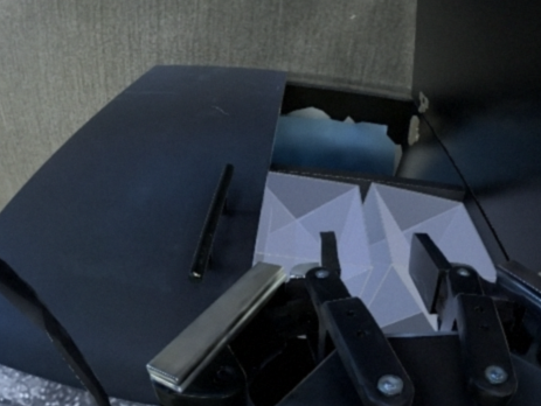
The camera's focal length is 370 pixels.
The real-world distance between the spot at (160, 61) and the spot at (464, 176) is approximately 30 in.
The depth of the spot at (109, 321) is 10 in.
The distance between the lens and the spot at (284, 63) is 34 in.
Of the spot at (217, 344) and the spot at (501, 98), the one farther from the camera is the spot at (501, 98).
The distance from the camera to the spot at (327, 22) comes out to 31 in.
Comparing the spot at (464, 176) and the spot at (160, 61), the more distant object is the spot at (160, 61).
